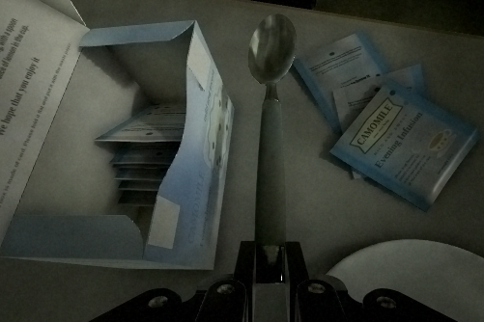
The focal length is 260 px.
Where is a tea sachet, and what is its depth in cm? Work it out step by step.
Pixel: (423, 145)
Endpoints: (359, 113), (454, 172)
Span in the image = √((454 − 359)² + (172 − 113)²) = 112 px
Physical span ≈ 7.3 cm
Depth = focal length × physical span / span in the image = 260 × 7.3 / 112 = 16.9 cm
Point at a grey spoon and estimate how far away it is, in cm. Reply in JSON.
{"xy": [270, 65], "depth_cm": 16.8}
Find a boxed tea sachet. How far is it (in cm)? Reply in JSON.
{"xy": [171, 120], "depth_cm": 17.2}
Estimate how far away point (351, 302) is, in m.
0.081
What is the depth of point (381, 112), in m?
0.189
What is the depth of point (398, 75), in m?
0.196
